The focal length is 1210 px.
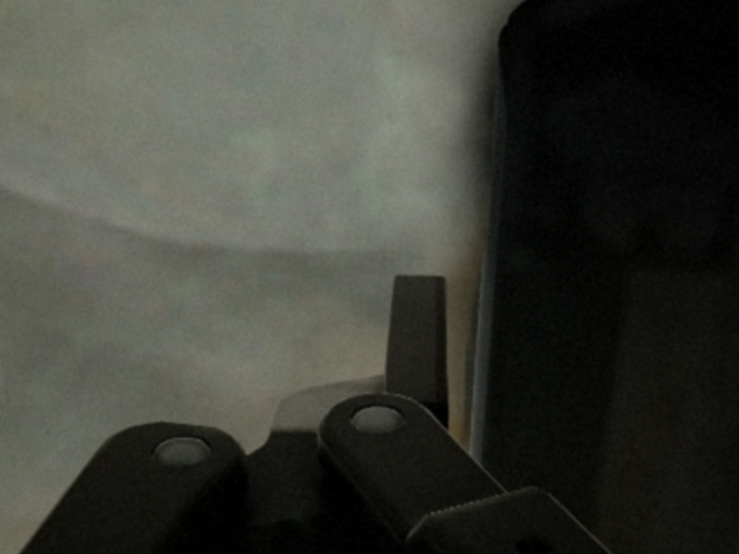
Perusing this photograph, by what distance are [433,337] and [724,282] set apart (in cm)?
5.0

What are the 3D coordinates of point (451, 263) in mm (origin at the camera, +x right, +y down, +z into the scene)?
(12, -2, 177)

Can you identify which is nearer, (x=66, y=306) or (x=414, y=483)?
(x=414, y=483)

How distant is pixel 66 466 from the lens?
0.584 ft

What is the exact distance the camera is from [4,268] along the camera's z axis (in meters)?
0.158

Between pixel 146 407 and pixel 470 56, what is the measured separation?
68 mm

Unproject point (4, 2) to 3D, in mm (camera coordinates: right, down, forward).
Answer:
(-42, -32, 143)

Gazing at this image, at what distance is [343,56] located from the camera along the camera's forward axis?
15.4 centimetres

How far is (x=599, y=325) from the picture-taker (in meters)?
0.173

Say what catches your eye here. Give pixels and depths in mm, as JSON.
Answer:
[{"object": "black bar", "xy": [658, 402], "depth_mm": 178}]

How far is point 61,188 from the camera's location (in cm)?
15.5

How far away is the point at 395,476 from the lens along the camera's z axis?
10.7 cm

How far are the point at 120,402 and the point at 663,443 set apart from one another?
8.1 centimetres

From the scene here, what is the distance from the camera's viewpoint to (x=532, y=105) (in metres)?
0.158

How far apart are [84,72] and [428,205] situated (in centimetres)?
4.9

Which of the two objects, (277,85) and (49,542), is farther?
(277,85)

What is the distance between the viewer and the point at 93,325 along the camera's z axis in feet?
0.539

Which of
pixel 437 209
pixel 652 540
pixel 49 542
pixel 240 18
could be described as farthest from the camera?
pixel 652 540
